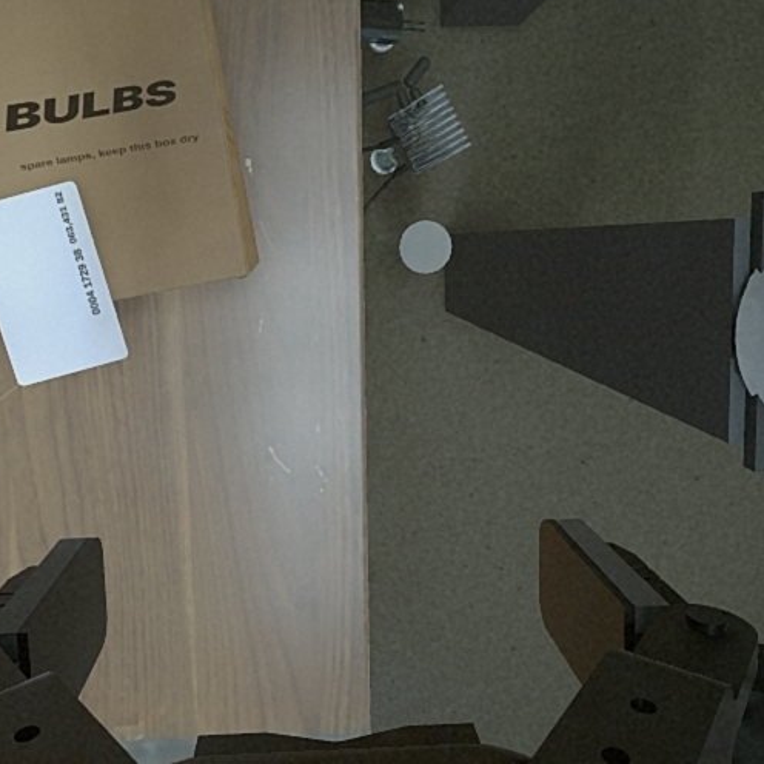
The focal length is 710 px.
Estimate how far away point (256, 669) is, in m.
0.452
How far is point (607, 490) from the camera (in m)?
1.356
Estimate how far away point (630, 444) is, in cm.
134.8
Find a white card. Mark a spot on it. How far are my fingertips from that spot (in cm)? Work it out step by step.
Where the fingertips would meet: at (322, 561), depth ≈ 14.6 cm
White card: at (80, 328), depth ≈ 33.6 cm
Forward = object depth - fingertip depth = 33.6 - 14.6 = 19.0 cm
Right of the fingertips ≈ -11.3 cm
Down from the fingertips ≈ -4.5 cm
Total distance = sqrt(forward^2 + right^2 + down^2) = sqrt(19.0^2 + (-11.3)^2 + (-4.5)^2) = 22.6 cm
